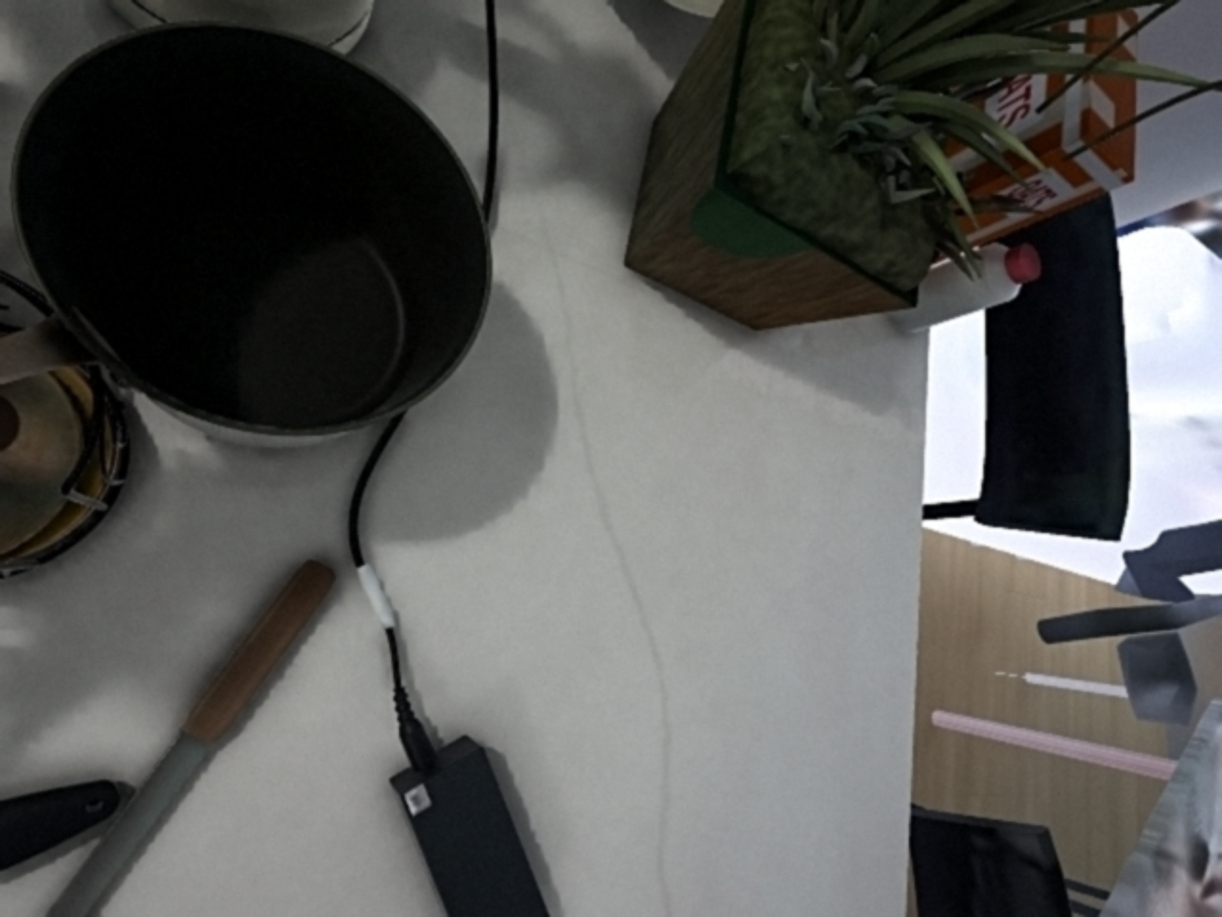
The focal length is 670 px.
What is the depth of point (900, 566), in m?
0.585
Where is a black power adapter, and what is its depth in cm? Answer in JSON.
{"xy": [455, 851], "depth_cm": 34.2}
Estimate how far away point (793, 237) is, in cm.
38.1
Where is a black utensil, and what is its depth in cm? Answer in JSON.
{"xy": [29, 837], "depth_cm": 27.5}
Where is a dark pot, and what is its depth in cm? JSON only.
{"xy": [142, 218], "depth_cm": 33.1}
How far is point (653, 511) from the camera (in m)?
0.467
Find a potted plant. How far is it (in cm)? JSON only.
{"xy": [747, 205], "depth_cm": 36.3}
